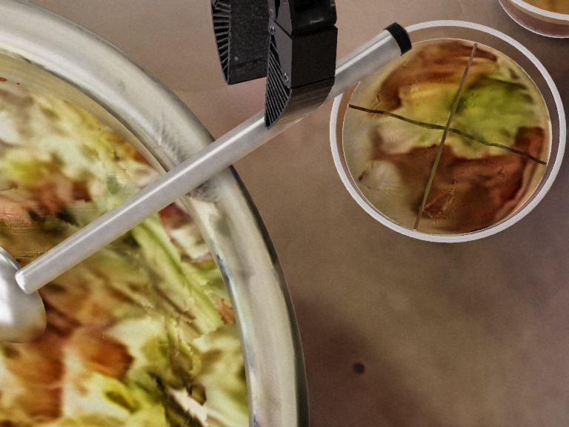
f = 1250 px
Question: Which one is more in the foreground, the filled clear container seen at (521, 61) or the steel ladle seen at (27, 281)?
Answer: the steel ladle

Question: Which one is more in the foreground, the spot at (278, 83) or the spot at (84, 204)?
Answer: the spot at (278, 83)

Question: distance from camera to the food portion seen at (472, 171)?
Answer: 77.6 centimetres

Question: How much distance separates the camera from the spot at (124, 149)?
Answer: 75.1 centimetres

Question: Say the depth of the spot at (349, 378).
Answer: 82.8 centimetres

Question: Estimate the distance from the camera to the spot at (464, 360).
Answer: 82.4 centimetres

